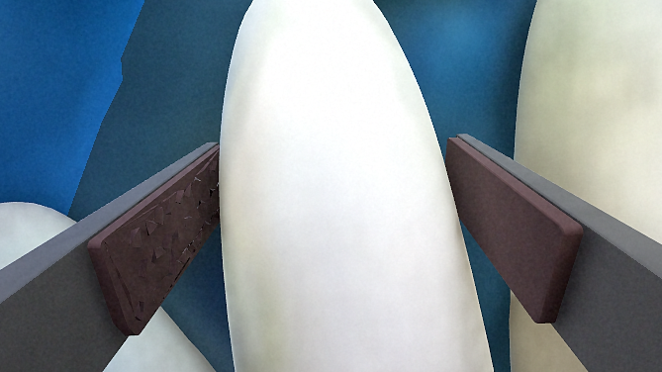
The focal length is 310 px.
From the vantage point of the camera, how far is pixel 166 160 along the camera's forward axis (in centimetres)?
12.5

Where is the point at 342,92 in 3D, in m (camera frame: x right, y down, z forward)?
(0.003, -0.020, 0.067)

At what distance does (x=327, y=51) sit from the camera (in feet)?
0.23

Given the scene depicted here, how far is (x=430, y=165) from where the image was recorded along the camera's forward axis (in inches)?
2.86

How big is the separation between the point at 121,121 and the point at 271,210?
3.92 inches

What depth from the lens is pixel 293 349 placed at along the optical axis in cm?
6.2

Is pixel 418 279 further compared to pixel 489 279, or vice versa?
pixel 489 279

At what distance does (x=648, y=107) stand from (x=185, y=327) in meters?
0.15

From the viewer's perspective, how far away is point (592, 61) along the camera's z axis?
7.8 centimetres

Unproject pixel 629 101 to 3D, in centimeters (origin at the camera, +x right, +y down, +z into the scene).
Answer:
(7.2, -2.0, 7.1)

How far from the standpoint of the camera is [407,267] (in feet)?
0.20

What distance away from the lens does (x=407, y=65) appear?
0.08 meters

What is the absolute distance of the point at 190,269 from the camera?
0.380ft

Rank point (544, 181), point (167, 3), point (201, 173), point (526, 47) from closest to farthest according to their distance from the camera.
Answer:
1. point (544, 181)
2. point (201, 173)
3. point (526, 47)
4. point (167, 3)

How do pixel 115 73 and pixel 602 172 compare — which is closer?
pixel 602 172

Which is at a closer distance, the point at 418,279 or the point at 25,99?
the point at 418,279

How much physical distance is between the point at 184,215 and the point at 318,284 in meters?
0.04

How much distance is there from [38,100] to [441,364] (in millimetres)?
153

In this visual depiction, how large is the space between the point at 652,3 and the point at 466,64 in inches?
1.97

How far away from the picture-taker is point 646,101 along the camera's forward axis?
0.07 meters

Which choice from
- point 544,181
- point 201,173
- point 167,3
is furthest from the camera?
point 167,3

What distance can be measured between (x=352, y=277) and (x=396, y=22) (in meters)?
0.10

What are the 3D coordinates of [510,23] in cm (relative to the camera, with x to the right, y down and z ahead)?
(6.8, -6.1, 11.4)
